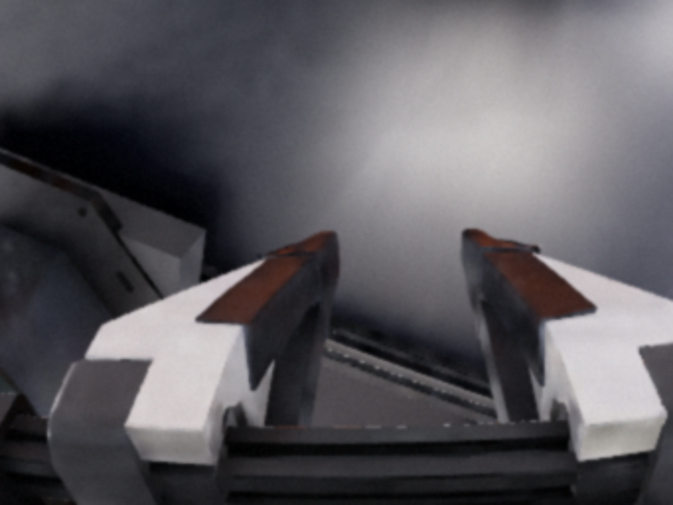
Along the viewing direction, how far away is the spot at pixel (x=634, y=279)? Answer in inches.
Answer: I'd estimate 11.0 inches.
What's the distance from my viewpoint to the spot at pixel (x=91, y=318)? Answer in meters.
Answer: 0.314 meters.
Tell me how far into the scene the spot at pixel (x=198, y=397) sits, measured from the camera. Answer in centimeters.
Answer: Estimated at 8.6 centimeters.
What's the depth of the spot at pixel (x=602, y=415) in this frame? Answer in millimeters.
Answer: About 76 millimeters from the camera.
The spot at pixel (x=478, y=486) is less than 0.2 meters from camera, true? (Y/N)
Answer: Y.
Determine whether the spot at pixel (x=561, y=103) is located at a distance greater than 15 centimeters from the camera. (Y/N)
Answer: Y.
